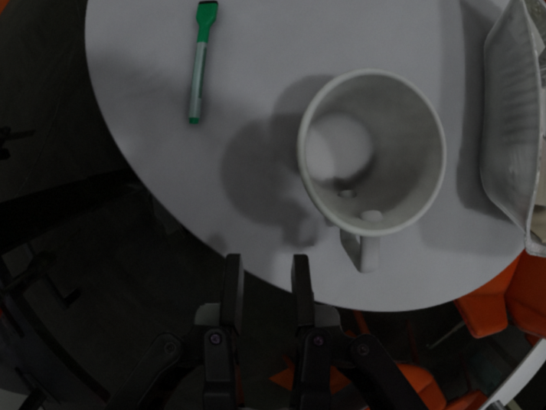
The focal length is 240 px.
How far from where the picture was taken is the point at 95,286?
1041 mm

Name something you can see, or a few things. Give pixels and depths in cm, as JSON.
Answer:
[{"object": "green marker", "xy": [201, 60], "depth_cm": 17.0}, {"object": "white cup", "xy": [355, 165], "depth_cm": 20.0}]

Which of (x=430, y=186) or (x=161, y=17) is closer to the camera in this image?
(x=430, y=186)

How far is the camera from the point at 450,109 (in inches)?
7.66

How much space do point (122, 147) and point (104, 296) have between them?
1.329 m

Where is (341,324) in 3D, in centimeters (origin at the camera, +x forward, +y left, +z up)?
(114.1, -37.4, -64.6)

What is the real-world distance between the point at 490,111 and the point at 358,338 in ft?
0.952

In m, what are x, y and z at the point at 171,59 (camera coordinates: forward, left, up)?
(0.177, 0.093, 0.134)

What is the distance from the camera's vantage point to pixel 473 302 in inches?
22.99

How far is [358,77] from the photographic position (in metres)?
0.108

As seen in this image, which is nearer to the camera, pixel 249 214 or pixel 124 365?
pixel 249 214

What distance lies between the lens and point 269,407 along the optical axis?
1.318 m

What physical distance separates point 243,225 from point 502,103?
312 mm

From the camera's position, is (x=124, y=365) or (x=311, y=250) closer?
(x=311, y=250)

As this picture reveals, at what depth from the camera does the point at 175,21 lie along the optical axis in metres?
0.167

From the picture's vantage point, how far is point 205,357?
7.5cm

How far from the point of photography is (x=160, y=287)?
3.436 feet

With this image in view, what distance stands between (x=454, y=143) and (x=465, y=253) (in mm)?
143
